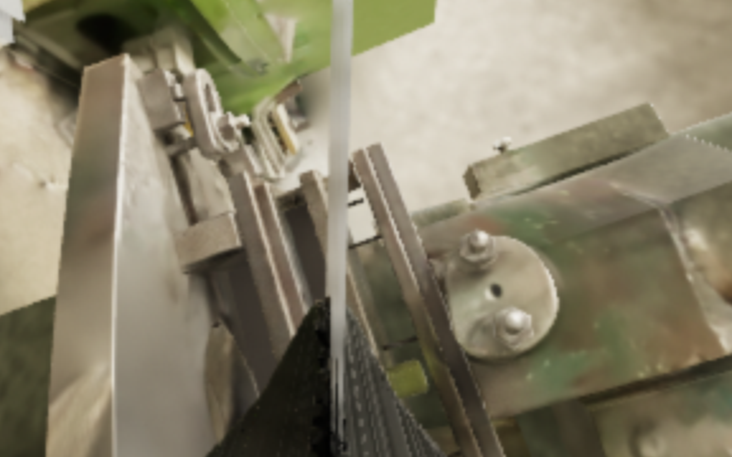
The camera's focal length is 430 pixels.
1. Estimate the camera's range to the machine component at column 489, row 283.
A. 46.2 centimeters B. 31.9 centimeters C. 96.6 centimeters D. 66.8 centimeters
A. 46.2 centimeters
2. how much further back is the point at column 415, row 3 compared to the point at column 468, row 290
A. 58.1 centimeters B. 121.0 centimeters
B. 121.0 centimeters
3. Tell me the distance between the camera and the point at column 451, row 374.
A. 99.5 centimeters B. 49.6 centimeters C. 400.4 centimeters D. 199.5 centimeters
B. 49.6 centimeters
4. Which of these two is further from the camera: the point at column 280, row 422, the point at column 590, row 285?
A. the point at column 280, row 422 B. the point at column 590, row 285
B. the point at column 590, row 285
